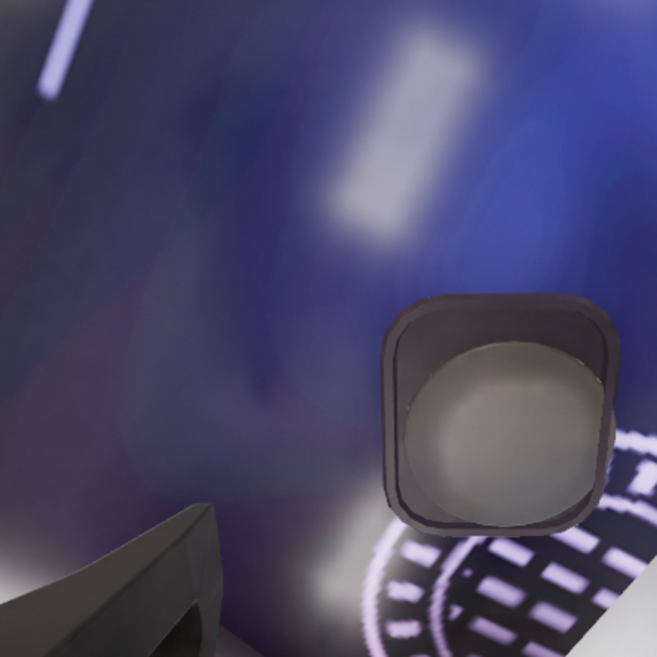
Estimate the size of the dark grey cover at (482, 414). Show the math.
Actual size ≈ 3.6 cm
Edge pixels: (381, 414), (614, 414)
Size in the image = 614 − 381 = 233 px
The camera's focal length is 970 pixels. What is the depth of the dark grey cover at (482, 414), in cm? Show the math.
Distance = focal length × actual size / size in the image = 970 × 3.6 / 233 = 15.0 cm
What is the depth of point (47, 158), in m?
0.134
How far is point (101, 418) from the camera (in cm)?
15.6
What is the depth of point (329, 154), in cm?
13.3
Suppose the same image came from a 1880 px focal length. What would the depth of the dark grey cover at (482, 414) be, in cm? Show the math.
Distance = focal length × actual size / size in the image = 1880 × 3.6 / 233 = 29.0 cm
